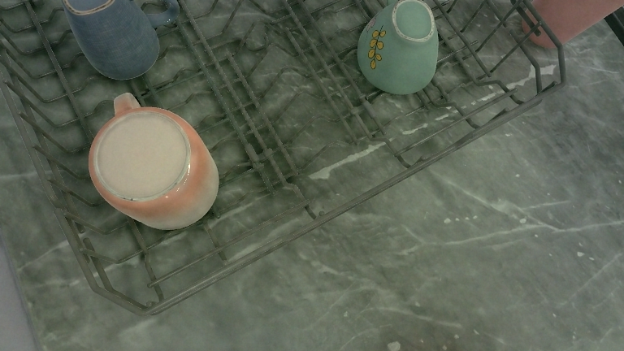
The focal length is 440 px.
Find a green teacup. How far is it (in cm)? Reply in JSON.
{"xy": [405, 46], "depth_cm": 41.2}
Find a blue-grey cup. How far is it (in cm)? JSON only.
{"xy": [126, 26], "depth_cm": 37.7}
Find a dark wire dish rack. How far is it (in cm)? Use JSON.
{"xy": [422, 162], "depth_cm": 36.9}
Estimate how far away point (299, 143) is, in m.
0.45
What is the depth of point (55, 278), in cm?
38.4
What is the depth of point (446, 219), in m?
0.45
